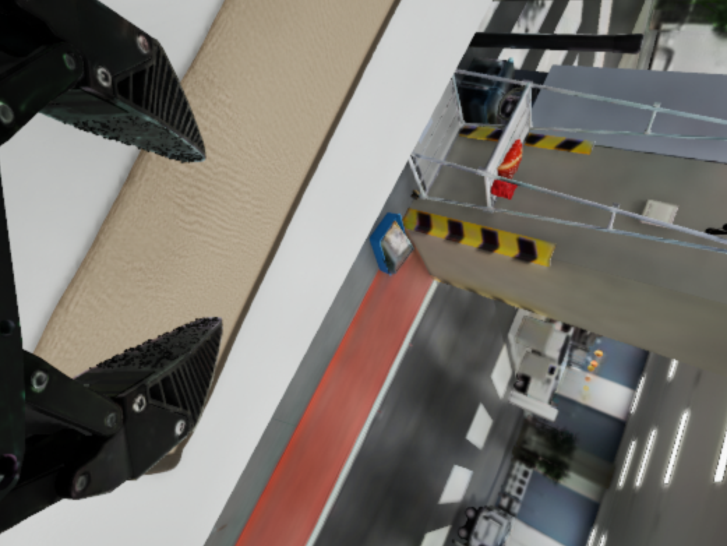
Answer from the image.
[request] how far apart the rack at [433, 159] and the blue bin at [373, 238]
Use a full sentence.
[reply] The distance from the rack at [433, 159] to the blue bin at [373, 238] is 470 mm.
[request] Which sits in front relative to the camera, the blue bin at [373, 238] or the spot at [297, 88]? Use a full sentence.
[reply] Measured from the camera, the closer of the blue bin at [373, 238] and the spot at [297, 88] is the spot at [297, 88].
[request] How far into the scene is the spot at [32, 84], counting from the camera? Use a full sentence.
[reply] In camera coordinates, the spot at [32, 84] has a depth of 92 mm.
